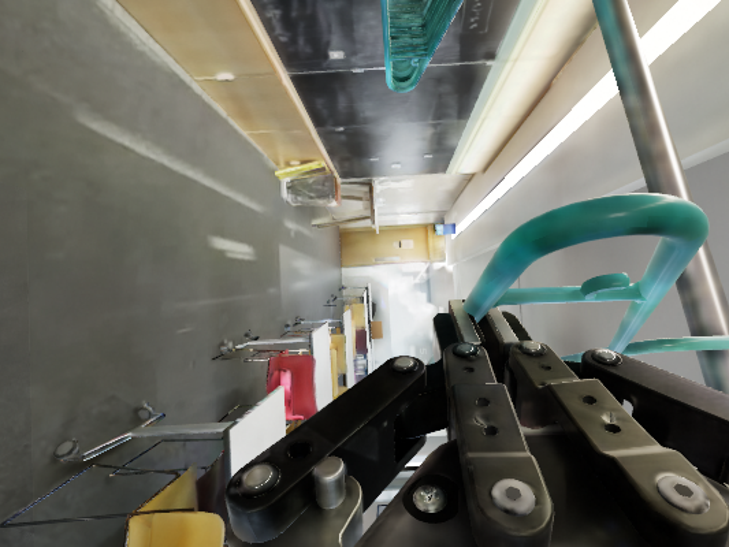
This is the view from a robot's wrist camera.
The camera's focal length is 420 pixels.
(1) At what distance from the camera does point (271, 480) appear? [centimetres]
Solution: 7.8
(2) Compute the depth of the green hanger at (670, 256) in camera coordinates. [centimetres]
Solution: 9.5
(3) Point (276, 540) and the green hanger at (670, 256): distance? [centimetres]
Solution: 10.3
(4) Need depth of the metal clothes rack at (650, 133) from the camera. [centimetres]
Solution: 31.2
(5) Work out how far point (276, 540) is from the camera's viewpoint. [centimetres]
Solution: 7.6
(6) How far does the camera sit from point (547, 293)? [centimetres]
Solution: 13.3
